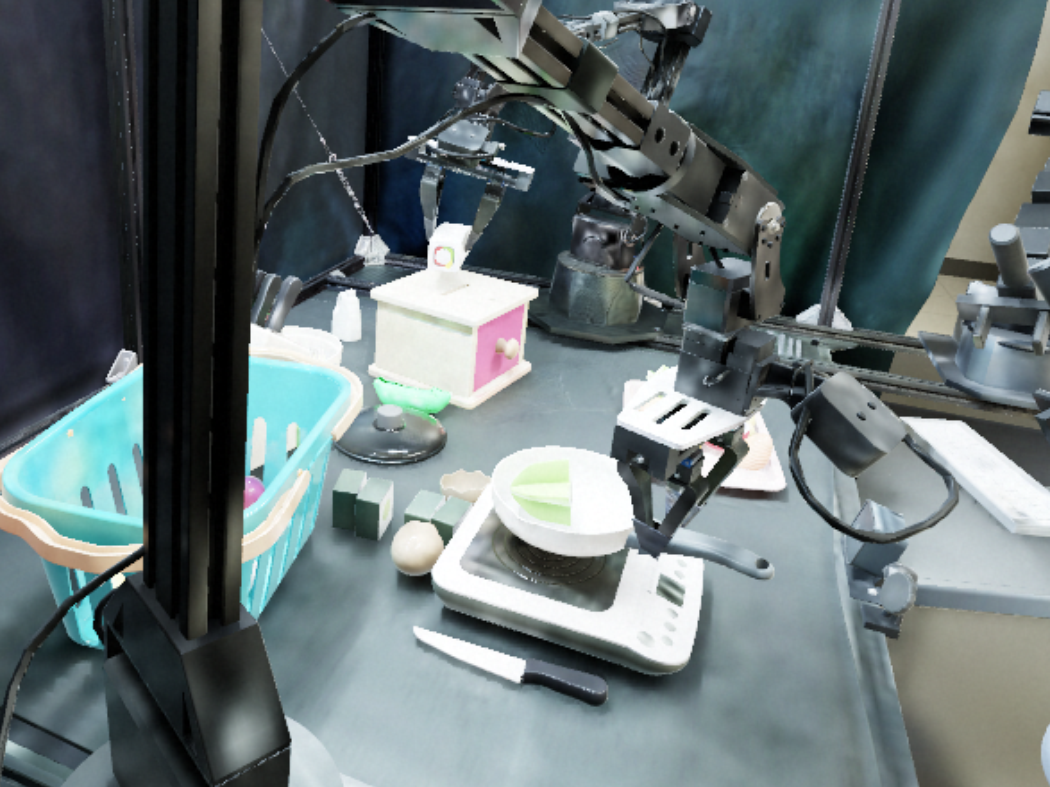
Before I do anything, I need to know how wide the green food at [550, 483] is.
47 millimetres wide.
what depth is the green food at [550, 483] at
That's 597 millimetres.
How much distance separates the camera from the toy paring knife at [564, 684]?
That's 517 millimetres.
